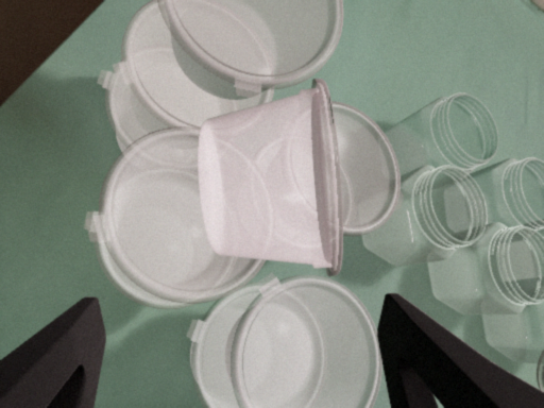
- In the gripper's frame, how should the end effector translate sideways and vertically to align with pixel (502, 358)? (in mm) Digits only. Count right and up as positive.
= 203, -218
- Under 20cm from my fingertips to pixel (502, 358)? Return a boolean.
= False
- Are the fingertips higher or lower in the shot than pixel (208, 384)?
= Higher
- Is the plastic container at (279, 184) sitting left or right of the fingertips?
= right
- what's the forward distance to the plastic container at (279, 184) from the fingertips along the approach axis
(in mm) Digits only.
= 42
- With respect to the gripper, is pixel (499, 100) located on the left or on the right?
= right
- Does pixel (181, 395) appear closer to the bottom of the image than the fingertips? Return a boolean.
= True
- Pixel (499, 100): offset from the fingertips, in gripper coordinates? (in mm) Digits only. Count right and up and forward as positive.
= 258, -68, 346
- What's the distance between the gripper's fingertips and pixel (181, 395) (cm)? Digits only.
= 16.4
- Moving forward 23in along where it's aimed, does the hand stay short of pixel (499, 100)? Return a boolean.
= False
